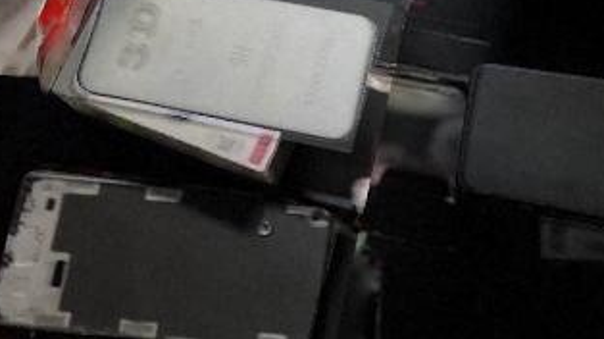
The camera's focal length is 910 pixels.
Prompt: the camera and the white rectangular slab at (x=312, y=54) less than 20cm apart?
Response: No

Prompt: If you stretched a string from the spot at pixel (x=54, y=234) straight to the white rectangular slab at (x=312, y=54), how long would it be?
Response: Roughly 15.2cm

Prompt: How much distance separates the camera from the spot at pixel (x=100, y=156)?
Response: Roughly 49.0cm

Prompt: Say the depth of the spot at pixel (x=345, y=264).
Response: Roughly 45.4cm

Prompt: In this picture, how far from the camera is the spot at pixel (x=4, y=85)?
Response: Roughly 50.9cm

Prompt: How far away from the viewer does the spot at pixel (x=64, y=334) sit?
Response: Roughly 46.9cm

Prompt: How far from the camera would you say the spot at pixel (x=77, y=280) is?
Response: Roughly 45.1cm

Prompt: Depth to the spot at pixel (x=72, y=239), please.
Response: Roughly 45.8cm

